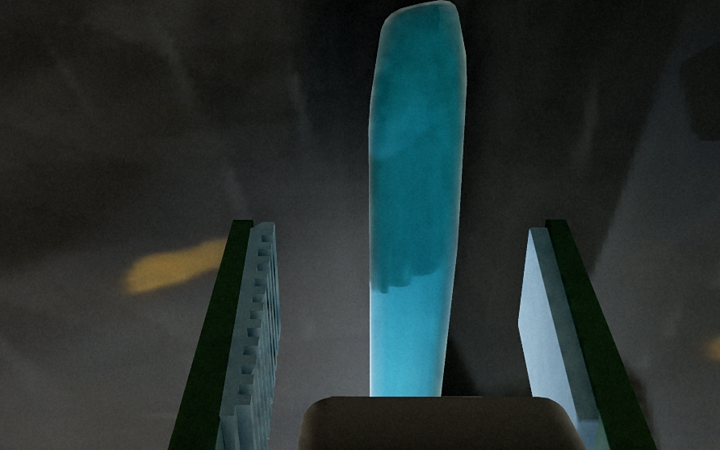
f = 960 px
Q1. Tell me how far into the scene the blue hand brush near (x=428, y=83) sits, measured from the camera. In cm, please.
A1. 13.1 cm or so.

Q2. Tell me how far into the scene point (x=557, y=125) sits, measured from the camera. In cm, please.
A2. 18.2 cm or so.

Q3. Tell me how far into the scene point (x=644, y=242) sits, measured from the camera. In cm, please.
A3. 20.9 cm or so.

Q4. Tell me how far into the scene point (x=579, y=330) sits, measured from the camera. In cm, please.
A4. 14.4 cm or so.

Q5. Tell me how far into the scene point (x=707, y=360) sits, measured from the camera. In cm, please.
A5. 24.5 cm or so.

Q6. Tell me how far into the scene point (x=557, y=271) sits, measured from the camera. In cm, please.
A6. 15.7 cm or so.

